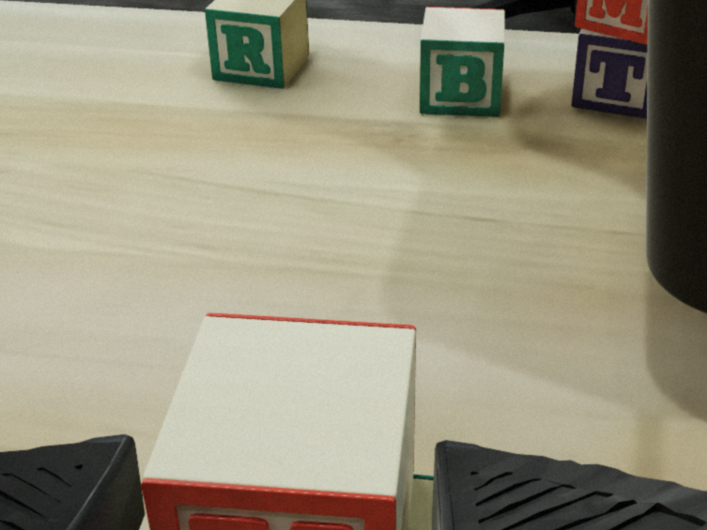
Question: What depth does the camera see the letter block at pixel (463,73) at, in millimeters?
Answer: About 357 mm

Question: Along the viewing direction, how far away is point (666,372), in millimeters?
Answer: About 258 mm

Question: How much distance separates the camera from point (387,265), in millimeters?
Answer: About 298 mm

Question: I want to know how far point (235,266) is from the camera. (in millimeters)
Answer: About 299 mm

Question: quick q: point (593,340) farther from cam than point (366,433)? Answer yes or no.
Answer: Yes

Question: The letter block at pixel (463,73) is how far from point (593,340), in millimeters?
Answer: About 126 mm

Question: Which is further into the scene, point (563,295) or point (395,493)?
Answer: Point (563,295)

